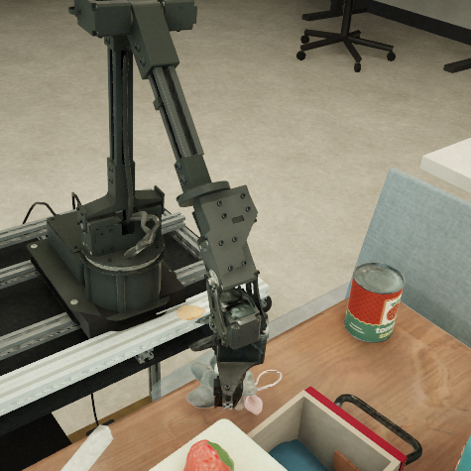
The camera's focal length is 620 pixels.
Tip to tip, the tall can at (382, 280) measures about 10.2 centimeters.
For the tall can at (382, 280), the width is 6.1 centimeters.
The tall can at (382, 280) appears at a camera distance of 77.0 centimeters.
